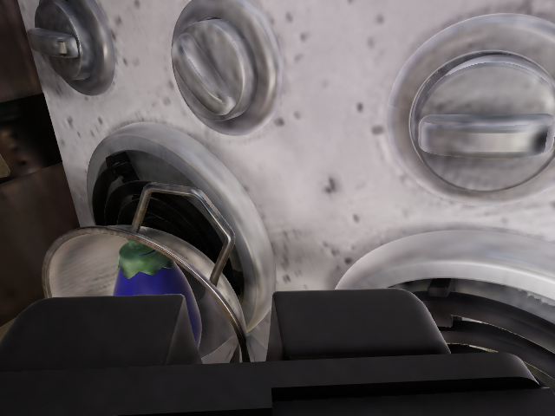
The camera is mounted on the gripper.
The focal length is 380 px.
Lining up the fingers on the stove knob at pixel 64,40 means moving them 7.7 cm to the left and 10.3 cm up.
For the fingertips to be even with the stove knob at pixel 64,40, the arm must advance 9.2 cm.
